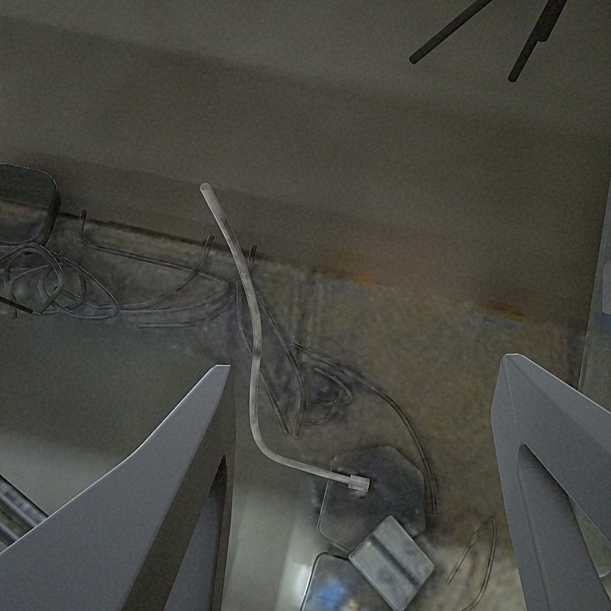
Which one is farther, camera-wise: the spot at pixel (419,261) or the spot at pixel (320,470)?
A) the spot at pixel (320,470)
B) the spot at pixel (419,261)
B)
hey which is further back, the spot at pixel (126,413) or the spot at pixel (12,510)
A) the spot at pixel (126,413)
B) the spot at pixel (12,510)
A)
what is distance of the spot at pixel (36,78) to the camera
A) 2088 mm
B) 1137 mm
B)
